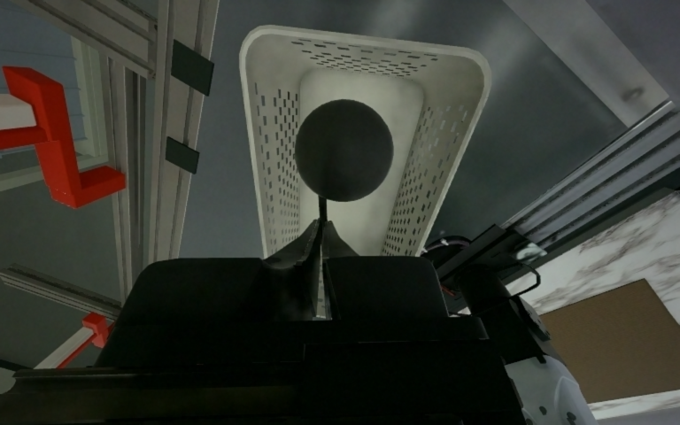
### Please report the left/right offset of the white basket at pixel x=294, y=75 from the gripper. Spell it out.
Three centimetres to the left.

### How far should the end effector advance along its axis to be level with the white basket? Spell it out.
Sixteen centimetres.

